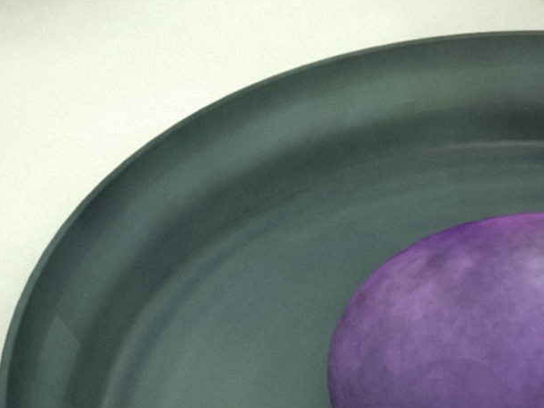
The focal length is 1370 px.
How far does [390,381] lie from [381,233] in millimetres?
119

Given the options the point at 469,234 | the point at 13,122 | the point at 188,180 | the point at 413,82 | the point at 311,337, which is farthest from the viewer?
the point at 13,122

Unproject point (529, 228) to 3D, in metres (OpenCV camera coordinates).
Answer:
(0.051, 0.005, 0.273)

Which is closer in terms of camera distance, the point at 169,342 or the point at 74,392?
the point at 74,392

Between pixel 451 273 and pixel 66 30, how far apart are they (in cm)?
25.8

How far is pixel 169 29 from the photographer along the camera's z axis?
483 mm

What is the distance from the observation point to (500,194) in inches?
15.25

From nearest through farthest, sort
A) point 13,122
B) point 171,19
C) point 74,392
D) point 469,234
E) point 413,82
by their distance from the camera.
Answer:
point 469,234 < point 74,392 < point 413,82 < point 13,122 < point 171,19

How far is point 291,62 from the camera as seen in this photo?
0.461m

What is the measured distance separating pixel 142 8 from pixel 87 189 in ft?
0.354

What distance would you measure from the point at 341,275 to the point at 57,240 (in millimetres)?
79

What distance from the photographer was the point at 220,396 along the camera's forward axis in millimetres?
332

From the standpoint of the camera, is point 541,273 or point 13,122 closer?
point 541,273

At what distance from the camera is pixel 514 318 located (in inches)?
10.05

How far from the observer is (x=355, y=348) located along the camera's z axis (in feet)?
0.887

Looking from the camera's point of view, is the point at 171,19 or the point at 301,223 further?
the point at 171,19

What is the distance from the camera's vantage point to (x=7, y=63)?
18.56 inches

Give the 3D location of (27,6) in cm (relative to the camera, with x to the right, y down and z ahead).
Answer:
(-9.0, -7.2, 50.2)

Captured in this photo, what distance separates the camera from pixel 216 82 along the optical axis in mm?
454

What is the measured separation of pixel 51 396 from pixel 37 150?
136 millimetres

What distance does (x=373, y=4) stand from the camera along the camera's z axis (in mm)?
489

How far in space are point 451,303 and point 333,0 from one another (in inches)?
9.85

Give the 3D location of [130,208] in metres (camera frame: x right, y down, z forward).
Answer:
(-0.037, 0.001, 0.354)
